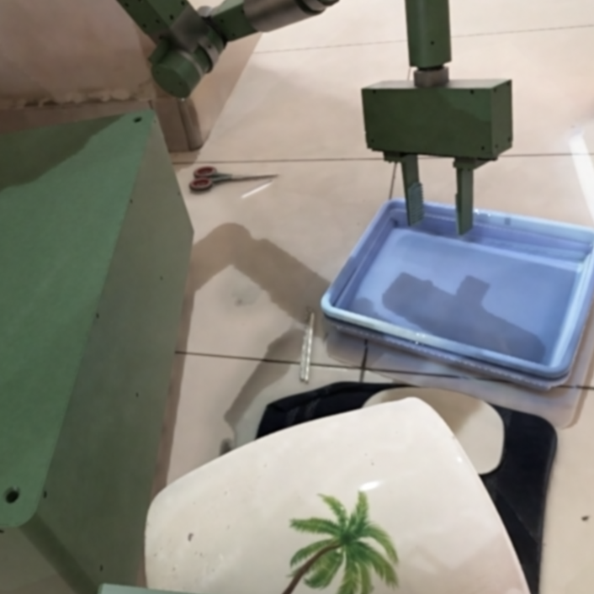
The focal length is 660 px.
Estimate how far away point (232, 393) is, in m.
0.745
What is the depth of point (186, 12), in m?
0.838
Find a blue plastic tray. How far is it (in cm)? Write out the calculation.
Position in the image: (504, 298)
Edge pixels: (356, 244), (589, 308)
Apparent size = √((589 - 356)² + (308 - 244)²) = 242 px
True size ≈ 26.3 cm
Depth = focal length · true size / apparent size = 660 · 26.3 / 242 = 71.7 cm
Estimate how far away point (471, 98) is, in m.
0.643
